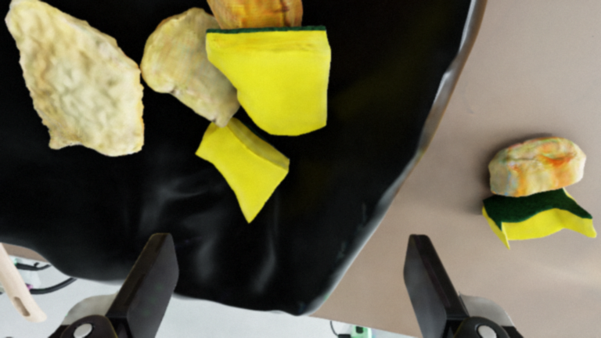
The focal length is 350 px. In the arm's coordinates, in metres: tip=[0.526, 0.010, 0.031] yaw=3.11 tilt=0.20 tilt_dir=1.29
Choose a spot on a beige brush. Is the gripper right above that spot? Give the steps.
Beige brush: at (8, 281)
Where the gripper would land: (301, 120)
Error right in the image ≈ -0.288 m
Error up in the image ≈ -0.195 m
Image right, in the arm's axes = (cos(yaw), sin(yaw)) = (cos(3.11), sin(3.11)) = (-1.000, 0.032)
Image up, in the arm's axes = (-sin(yaw), cos(yaw)) = (-0.032, -1.000)
Move = error right × image right + error up × image up = -0.288 × (-1.000, 0.032) + (-0.195) × (-0.032, -1.000) = (0.294, 0.186) m
New position = tip + move = (0.526, 0.010) + (0.294, 0.186) = (0.820, 0.196) m
Length of the move = √(0.294² + 0.186²) = 0.348 m
Lined up (within 0.02 m)? 0.348 ≥ 0.02, so no
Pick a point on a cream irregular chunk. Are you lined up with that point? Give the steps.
Cream irregular chunk: at (84, 88)
Where the gripper would land: (301, 120)
Error right in the image ≈ -0.107 m
Error up in the image ≈ 0.032 m
Image right, in the arm's axes = (cos(yaw), sin(yaw)) = (cos(3.11), sin(3.11)) = (-1.000, 0.032)
Image up, in the arm's axes = (-sin(yaw), cos(yaw)) = (-0.032, -1.000)
Move = error right × image right + error up × image up = -0.107 × (-1.000, 0.032) + 0.032 × (-0.032, -1.000) = (0.106, -0.035) m
New position = tip + move = (0.526, 0.010) + (0.106, -0.035) = (0.632, -0.025) m
Length of the move = √(0.106² + (-0.035)²) = 0.112 m
Lined up (within 0.02 m)? 0.112 ≥ 0.02, so no
